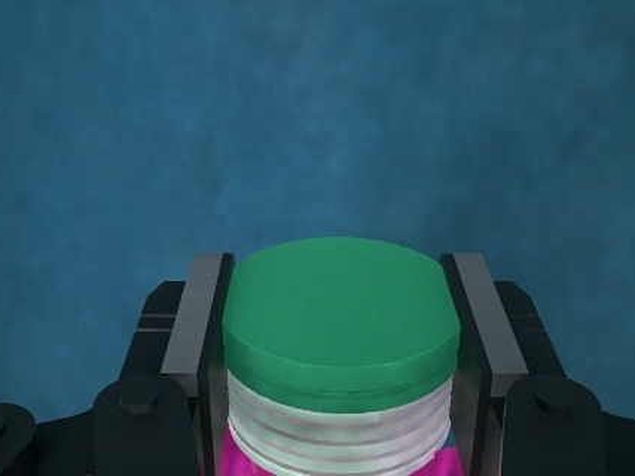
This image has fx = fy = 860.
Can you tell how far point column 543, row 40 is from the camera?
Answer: 25.4 centimeters
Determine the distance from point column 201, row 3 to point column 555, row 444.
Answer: 18.7 centimeters
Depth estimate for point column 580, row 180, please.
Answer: 26.6 centimeters
